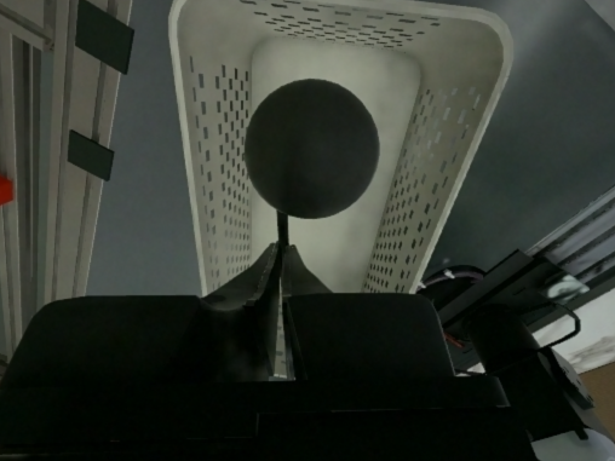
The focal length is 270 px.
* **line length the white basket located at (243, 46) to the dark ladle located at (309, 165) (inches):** 6.6
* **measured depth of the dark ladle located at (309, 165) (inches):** 4.1
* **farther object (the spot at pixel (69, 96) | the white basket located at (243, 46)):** spot at pixel (69, 96)
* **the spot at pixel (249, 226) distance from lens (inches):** 12.5
